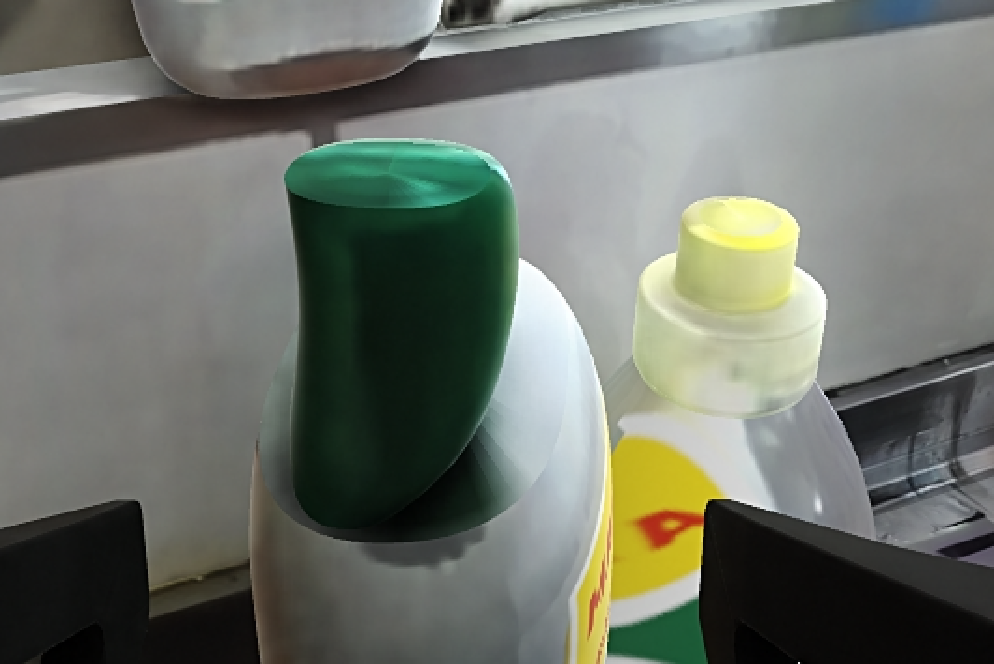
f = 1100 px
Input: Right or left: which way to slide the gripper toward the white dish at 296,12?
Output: Left
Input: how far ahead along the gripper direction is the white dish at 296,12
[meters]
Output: 0.195 meters
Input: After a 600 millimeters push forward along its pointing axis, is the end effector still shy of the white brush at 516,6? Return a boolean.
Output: False
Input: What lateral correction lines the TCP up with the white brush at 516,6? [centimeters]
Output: Right 2.3 centimeters
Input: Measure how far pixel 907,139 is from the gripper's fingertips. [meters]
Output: 0.378 meters
